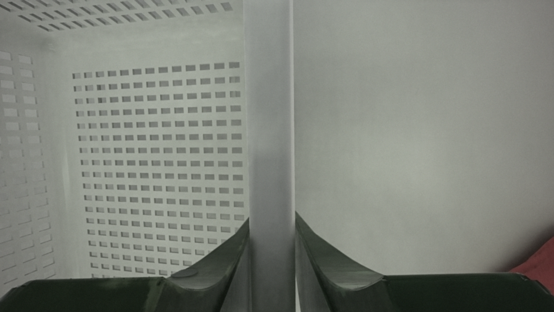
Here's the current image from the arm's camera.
**Please identify which of the white plastic basket at x=262, y=41 and the spot at x=85, y=226 is nearest the camera.**
The white plastic basket at x=262, y=41

**Please identify which of the spot at x=480, y=39 and the spot at x=88, y=31 is nearest the camera.**
The spot at x=88, y=31

**Please identify which of the spot at x=422, y=111 and the spot at x=123, y=141 is nearest the camera.**
The spot at x=123, y=141

**camera to the spot at x=435, y=33 distance pls
Use millimetres.**
257 mm

**If I drew a straight line from the spot at x=85, y=226 to the white plastic basket at x=262, y=41, how long would it be (millimetres)?**
263 mm

**So how far away from us is the spot at x=179, y=255 in this picture (millimetres)?**
230 mm

